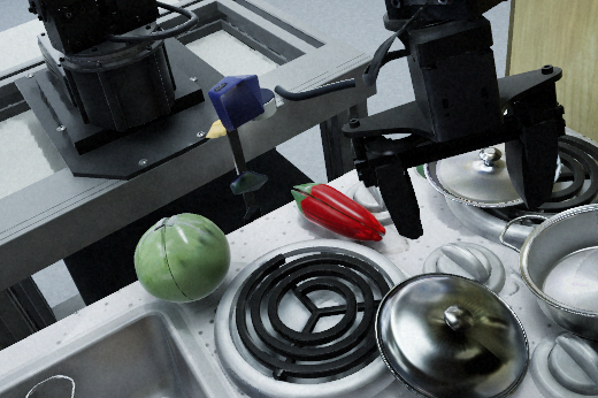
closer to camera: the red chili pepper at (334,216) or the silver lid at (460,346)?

The silver lid

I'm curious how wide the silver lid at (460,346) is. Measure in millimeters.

89 millimeters

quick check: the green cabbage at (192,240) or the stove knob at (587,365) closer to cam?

The stove knob

